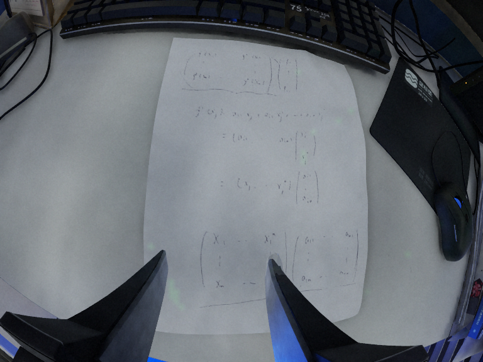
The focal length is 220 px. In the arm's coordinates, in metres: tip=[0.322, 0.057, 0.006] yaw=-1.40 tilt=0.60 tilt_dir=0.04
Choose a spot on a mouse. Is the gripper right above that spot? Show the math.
Mouse: at (452, 232)
Where the gripper would land: (213, 246)
Offset right in the image: about 0.305 m
Offset up in the image: about 0.008 m
Image right, in the arm's axes = (cos(yaw), sin(yaw)) = (cos(-1.40), sin(-1.40)) = (0.170, -0.985)
Image up, in the arm's axes = (-sin(yaw), cos(yaw)) = (0.985, 0.170)
Move = offset right * image right + offset up * image up = 0.305 * (0.170, -0.985) + 0.008 * (0.985, 0.170) = (0.060, -0.299) m
Target = tip + move = (0.322, 0.057) + (0.060, -0.299) = (0.382, -0.242) m
Distance to move = sqrt(0.060^2 + (-0.299)^2) = 0.305 m
Lined up (within 0.02 m)? 0.305 >= 0.02, so no
